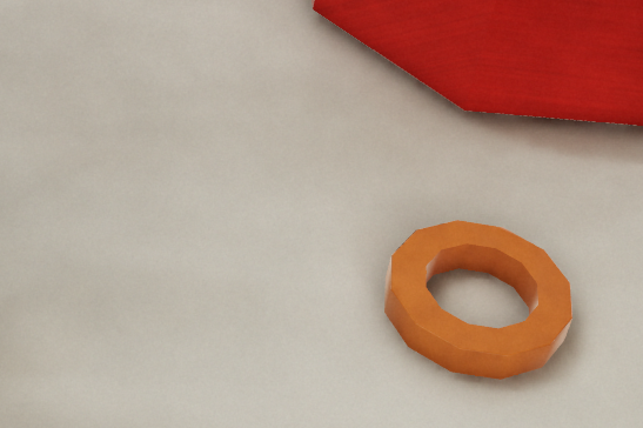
Am I right that the big washer is wider than 20 millimeters? (Y/N)
=> Y
Need depth of the big washer from the camera. Give it in mm. Digits only.
=> 348
